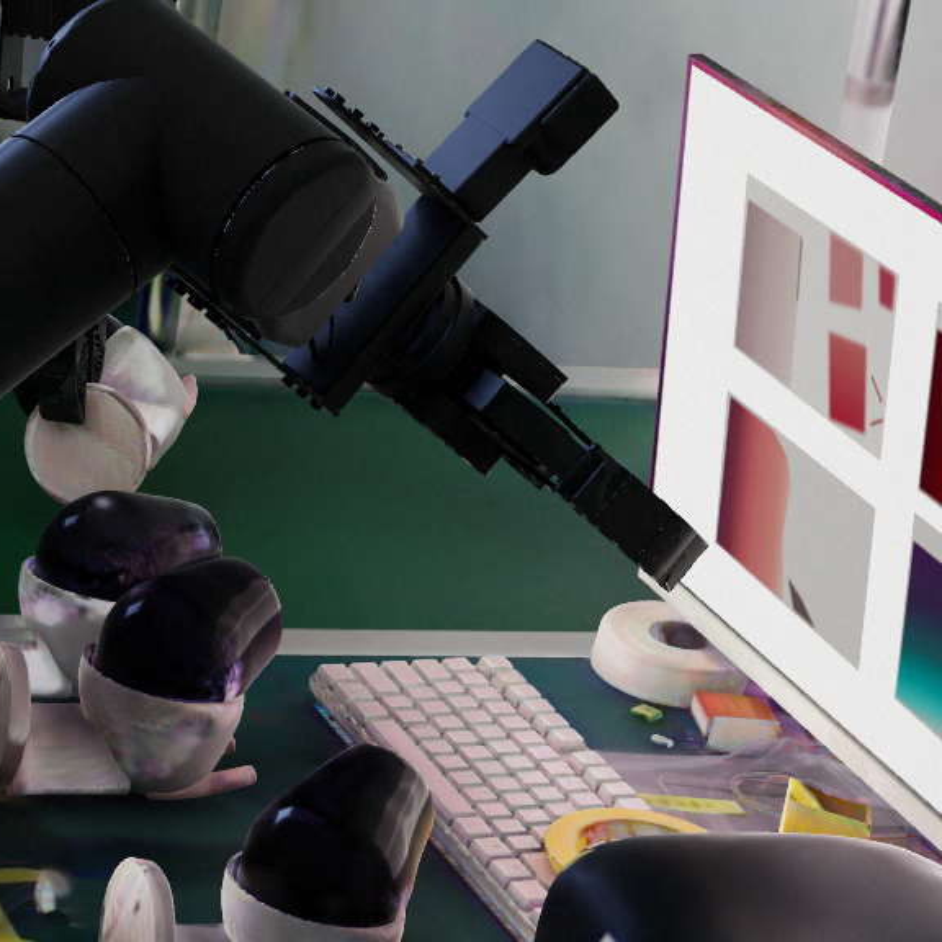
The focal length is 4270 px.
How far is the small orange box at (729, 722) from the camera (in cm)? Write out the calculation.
Actual span ≈ 5.3 cm
Edge pixels: (693, 718), (781, 728)
Span in pixels = √((781 − 693)² + (728 − 718)²) = 89 px
Distance from the camera = focal length × actual span / span in pixels = 4270 × 5.3 / 89 = 254.3 cm
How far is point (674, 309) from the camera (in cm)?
241.9
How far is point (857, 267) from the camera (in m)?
2.205
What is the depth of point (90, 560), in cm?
230.4
